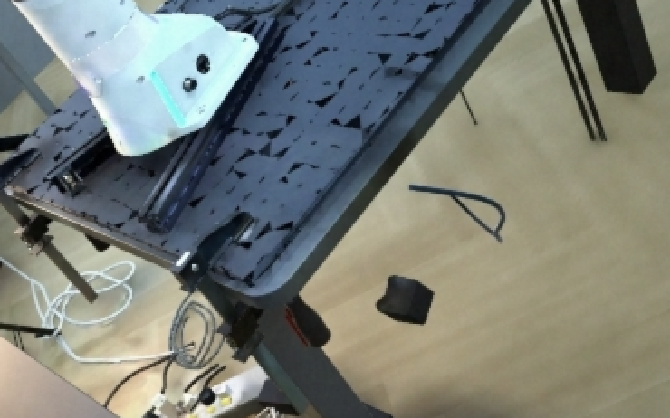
Q: How far off is point [75, 210] from whoever took this picture? I need it in metres. Answer in JSON.
A: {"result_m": 1.101}
Q: How do point [609, 89] and point [326, 131] compare, which is closer to the camera? Answer in JSON.
A: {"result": "point [326, 131]"}
Q: Give the depth of point [390, 225] relative to the camera. I need it in metres. Answer in JSON.
A: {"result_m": 1.950}
Q: Guess how far point [341, 71] is from the lens. I need it in metres. Answer in JSON.
A: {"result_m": 1.042}
